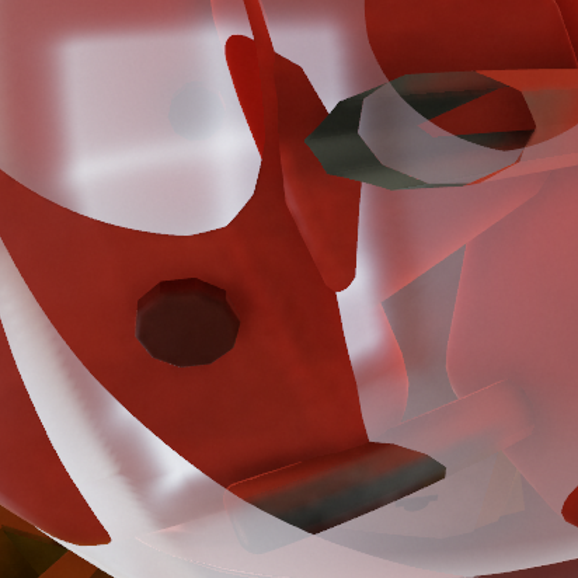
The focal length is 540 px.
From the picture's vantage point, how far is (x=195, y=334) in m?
0.019

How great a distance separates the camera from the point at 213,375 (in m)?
0.022

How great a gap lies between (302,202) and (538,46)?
0.038 feet

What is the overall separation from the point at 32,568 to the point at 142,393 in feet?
0.182

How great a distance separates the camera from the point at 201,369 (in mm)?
22

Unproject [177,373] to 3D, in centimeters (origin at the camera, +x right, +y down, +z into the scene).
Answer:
(-0.5, 0.3, 2.2)

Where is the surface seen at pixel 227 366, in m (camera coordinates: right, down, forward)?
(-0.003, 0.003, 0.022)

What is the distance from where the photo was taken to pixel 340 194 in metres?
0.019

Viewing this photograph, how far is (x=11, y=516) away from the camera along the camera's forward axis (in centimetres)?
5.7

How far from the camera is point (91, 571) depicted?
0.048 m

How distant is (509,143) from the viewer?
0.064 feet

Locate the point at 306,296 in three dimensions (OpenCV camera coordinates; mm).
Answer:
(1, 0, 21)

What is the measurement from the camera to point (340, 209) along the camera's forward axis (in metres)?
0.019

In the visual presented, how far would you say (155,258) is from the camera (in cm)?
1.8
